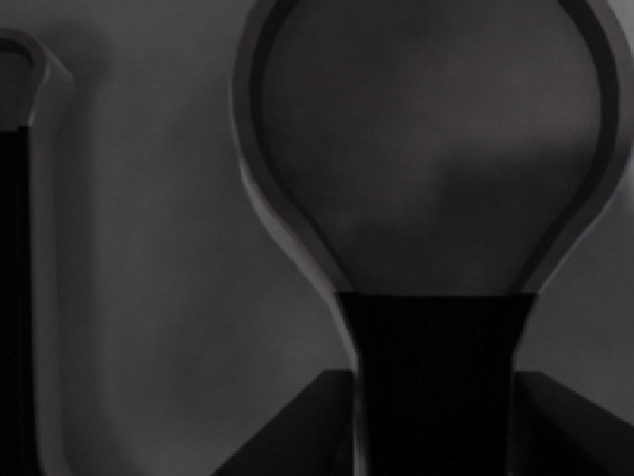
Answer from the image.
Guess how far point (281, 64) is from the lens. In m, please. approx. 0.110 meters
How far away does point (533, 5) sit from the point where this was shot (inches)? approx. 4.4 inches
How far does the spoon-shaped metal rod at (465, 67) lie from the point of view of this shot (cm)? approx. 11.0 centimeters
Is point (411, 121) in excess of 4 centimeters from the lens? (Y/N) Y
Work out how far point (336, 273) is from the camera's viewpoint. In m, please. approx. 0.101 meters
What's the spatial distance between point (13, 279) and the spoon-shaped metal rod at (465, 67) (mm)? approx. 92 millimeters
